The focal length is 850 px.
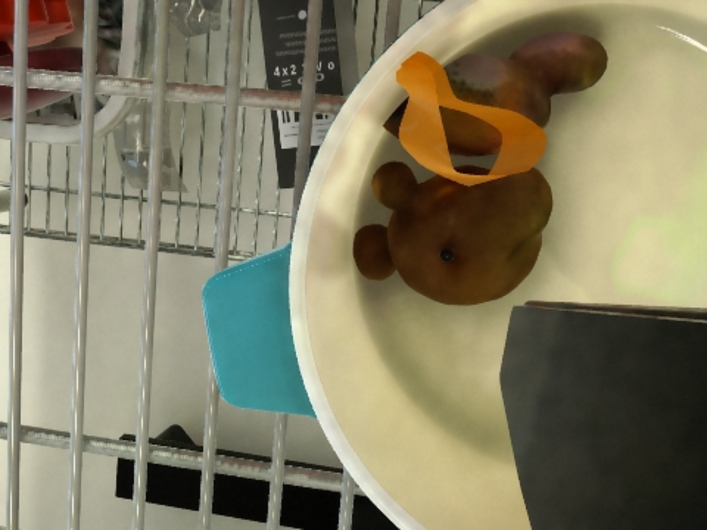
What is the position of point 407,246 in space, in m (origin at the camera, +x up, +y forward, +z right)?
(0.004, 0.192, 0.012)

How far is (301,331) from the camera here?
0.531 ft

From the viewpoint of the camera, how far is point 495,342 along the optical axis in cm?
21.7

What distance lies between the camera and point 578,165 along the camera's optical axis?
0.21m

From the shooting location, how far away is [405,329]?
22.0cm

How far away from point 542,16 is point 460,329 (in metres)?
0.08

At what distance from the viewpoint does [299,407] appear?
0.17 metres

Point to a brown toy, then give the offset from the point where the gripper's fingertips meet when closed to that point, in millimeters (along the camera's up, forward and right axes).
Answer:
(480, 220), offset (18, 96, 40)

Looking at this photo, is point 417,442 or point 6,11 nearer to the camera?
point 417,442

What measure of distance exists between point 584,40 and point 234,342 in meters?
0.10

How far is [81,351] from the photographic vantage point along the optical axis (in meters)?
0.24

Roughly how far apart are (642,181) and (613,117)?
0.02m

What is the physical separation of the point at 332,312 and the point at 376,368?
29 mm

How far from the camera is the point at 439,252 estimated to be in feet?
0.62

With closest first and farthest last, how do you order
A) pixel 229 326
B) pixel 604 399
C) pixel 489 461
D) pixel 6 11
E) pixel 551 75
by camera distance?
pixel 604 399, pixel 229 326, pixel 551 75, pixel 489 461, pixel 6 11

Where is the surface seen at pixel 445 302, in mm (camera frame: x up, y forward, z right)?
(-9, 199, 22)

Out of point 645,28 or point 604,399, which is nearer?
point 604,399

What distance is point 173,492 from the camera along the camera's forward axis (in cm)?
94.5
